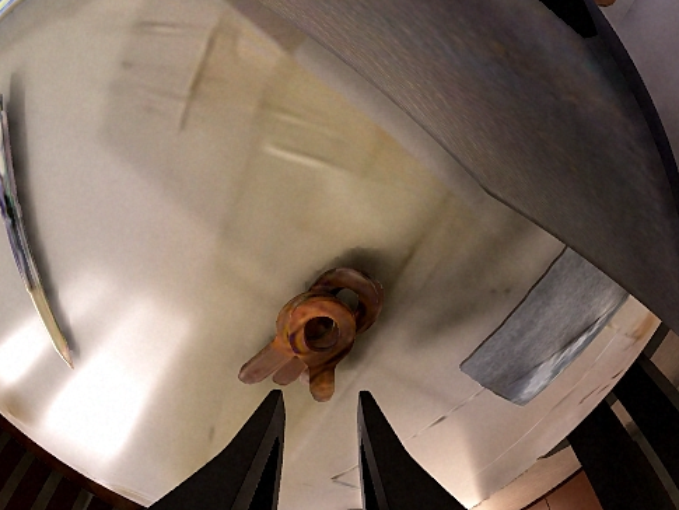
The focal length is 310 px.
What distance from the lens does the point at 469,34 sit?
0.017 metres

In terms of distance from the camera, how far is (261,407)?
0.079m

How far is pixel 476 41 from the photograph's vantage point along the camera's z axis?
1.8cm

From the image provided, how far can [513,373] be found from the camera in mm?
111

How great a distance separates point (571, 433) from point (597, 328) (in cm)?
36.0

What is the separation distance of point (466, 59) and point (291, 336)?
8.3 centimetres

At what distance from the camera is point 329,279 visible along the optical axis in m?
0.087

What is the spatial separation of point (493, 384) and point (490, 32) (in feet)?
0.432

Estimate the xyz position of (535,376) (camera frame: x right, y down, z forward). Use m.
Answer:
(0.086, 0.055, 0.113)

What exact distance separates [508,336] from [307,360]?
0.239ft

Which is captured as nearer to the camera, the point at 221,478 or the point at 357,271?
the point at 221,478

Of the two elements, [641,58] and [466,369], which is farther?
[466,369]

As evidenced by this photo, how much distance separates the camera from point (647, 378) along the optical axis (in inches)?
8.79

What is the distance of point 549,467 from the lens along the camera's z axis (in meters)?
1.100

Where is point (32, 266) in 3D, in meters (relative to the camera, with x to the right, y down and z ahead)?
(-0.131, 0.009, 0.088)

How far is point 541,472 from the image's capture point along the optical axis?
1118 millimetres

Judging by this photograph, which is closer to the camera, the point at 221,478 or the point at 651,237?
the point at 651,237
